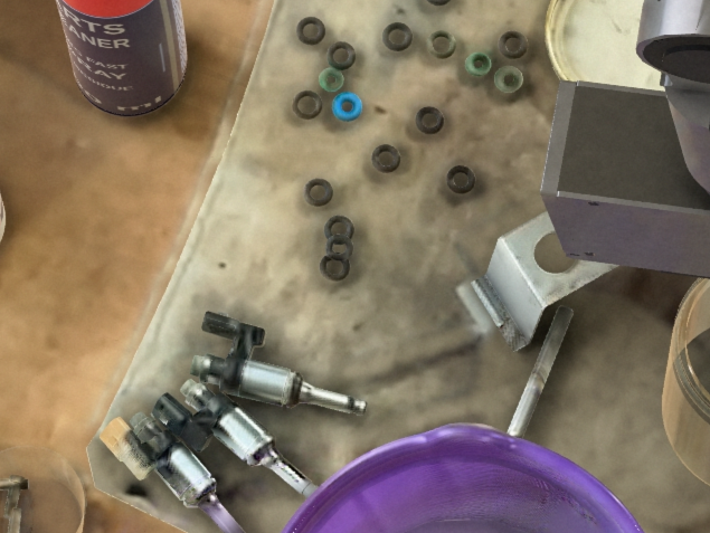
1. What's the depth to pixel 290,91? Roughly is fine. Say it as you would aloud.
One hundred eighty-six centimetres
2. Estimate how far from the lens the steel injector at 261,383 is. Roughly is fine. Say it as you would aloud.
One hundred seventy-nine centimetres
3. How far is pixel 133,324 to the steel injector at 261,383? Roughly is fine. Say it as you would aloud.
Seven centimetres
4. how far between pixel 464,241 and the spray can at 141,51
Roughly is fine. Say it as you would aloud.
Eighteen centimetres
5. For my depth test, please say which of pixel 464,241 and pixel 666,78 is the farther object.
Pixel 464,241
6. what depth is the spray can at 141,51 at
Roughly is fine. Say it as you would aloud.
One hundred seventy-eight centimetres
7. How far away from the viewer does pixel 457,477 sit? Roughly is fine. Say it as you would aloud.
One hundred sixty-eight centimetres
